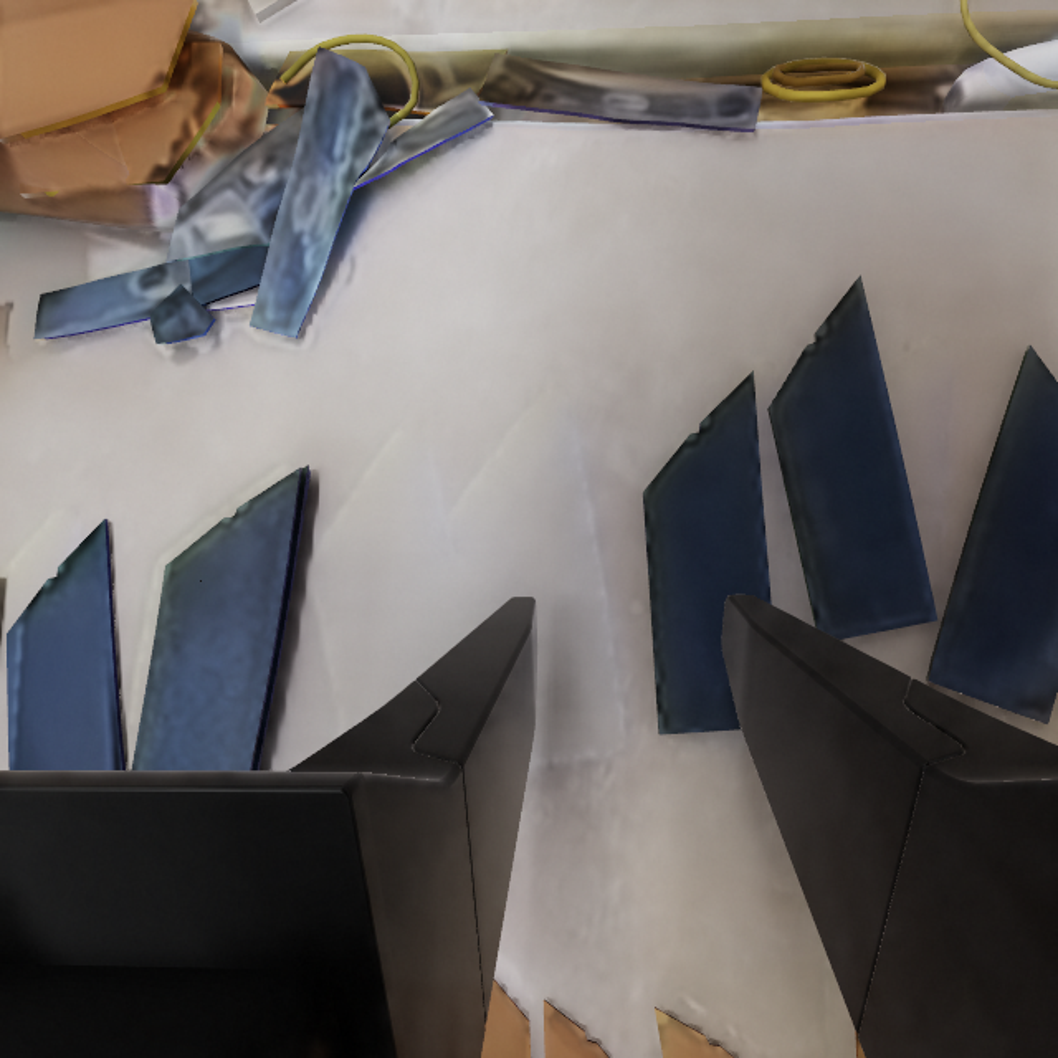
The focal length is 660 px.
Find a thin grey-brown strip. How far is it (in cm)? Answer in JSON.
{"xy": [544, 96], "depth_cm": 13.4}
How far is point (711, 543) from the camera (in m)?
0.126
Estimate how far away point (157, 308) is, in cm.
13.4
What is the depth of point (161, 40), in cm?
12.3
